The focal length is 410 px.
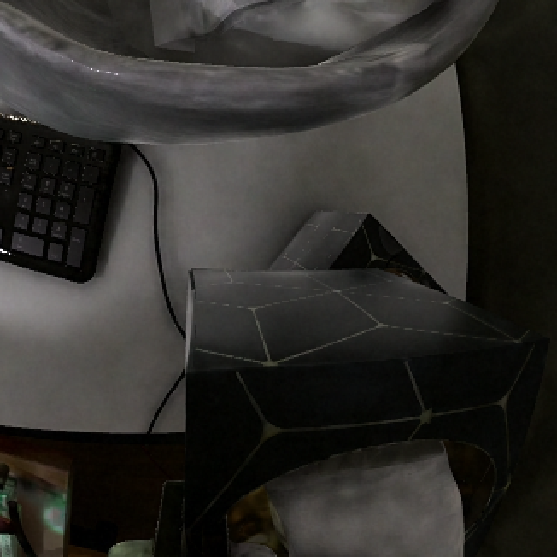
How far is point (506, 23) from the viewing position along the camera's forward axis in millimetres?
331

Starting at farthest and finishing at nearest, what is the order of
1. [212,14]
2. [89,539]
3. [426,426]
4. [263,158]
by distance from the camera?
[89,539] → [263,158] → [212,14] → [426,426]

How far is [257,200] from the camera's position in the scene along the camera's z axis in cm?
37.7

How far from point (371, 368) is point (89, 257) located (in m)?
0.311

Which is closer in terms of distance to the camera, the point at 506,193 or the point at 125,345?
the point at 125,345

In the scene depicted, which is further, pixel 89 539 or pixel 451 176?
pixel 89 539

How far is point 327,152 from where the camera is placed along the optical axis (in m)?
0.384

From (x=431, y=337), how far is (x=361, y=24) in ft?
0.398

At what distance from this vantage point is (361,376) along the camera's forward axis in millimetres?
98

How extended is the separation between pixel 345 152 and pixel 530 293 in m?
0.246

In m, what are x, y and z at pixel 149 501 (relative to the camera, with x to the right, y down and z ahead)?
(-0.397, 0.771, 1.210)

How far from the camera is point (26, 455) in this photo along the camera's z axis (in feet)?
1.270

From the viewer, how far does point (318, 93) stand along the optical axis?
10.1cm

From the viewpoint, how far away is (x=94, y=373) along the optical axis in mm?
372

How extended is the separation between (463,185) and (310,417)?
405 mm

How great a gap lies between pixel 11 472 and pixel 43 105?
1.497ft

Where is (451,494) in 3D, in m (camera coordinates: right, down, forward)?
(0.057, 0.069, 0.112)

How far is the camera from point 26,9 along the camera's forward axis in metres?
0.141

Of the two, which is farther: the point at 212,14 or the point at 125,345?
the point at 125,345

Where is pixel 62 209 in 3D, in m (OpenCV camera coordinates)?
(-0.189, -0.058, 0.321)

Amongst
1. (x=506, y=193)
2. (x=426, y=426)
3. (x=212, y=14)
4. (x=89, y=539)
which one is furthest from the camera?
(x=89, y=539)

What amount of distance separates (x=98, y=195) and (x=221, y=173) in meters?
0.114

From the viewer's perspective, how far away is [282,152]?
375mm
